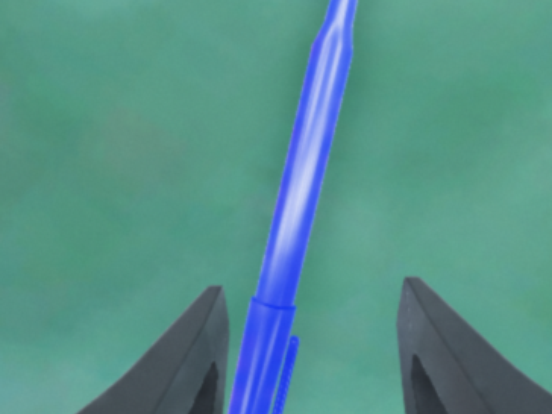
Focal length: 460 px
Query: How far are you from the blue marker pen? Measure from the fingertips.
Result: I estimate 31 millimetres.
Query: Would the spot at pixel (322,161) remain out ahead of the end effector after it moves 50 millimetres forward? Yes or no?
Result: no
Query: Could you work out how far sideways the hand must move to line up with the spot at pixel (288,273)?
Result: That's 6 millimetres left.
